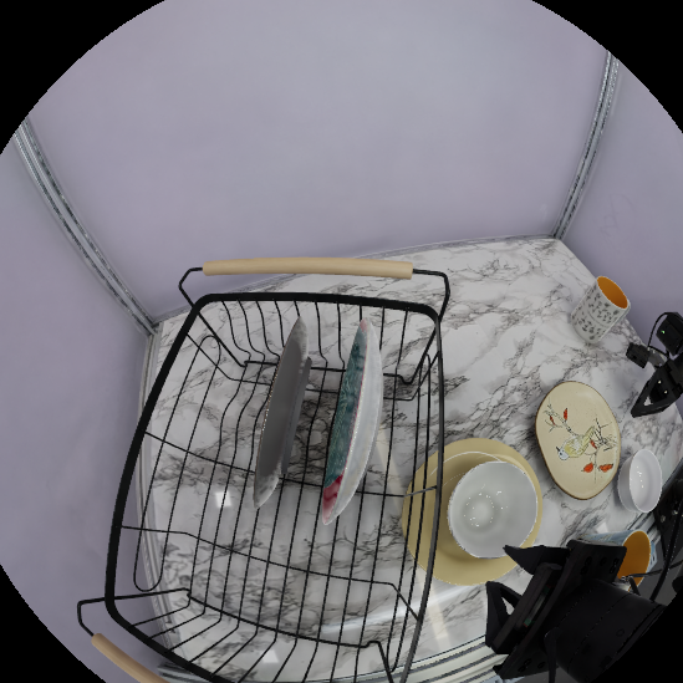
For the point at [327, 543] versus the gray plate @ [283, 408], the deeper object is the point at [327, 543].
For the beige plate @ [580, 411] versus the point at [202, 597], the deeper object is the beige plate @ [580, 411].
For the black wire dish rack @ [356, 266] versus the point at [230, 341], the deeper object is the point at [230, 341].
For the point at [483, 562] versus the white mug @ [596, 322], the deeper object is the white mug @ [596, 322].
For the point at [343, 483] versus the white bowl @ [641, 474], the deeper object is the white bowl @ [641, 474].
For the point at [396, 484] versus the point at [416, 530], the deeper object is the point at [396, 484].
The vector from the black wire dish rack @ [356, 266] to the white bowl @ [641, 474] has a length of 60 centimeters.
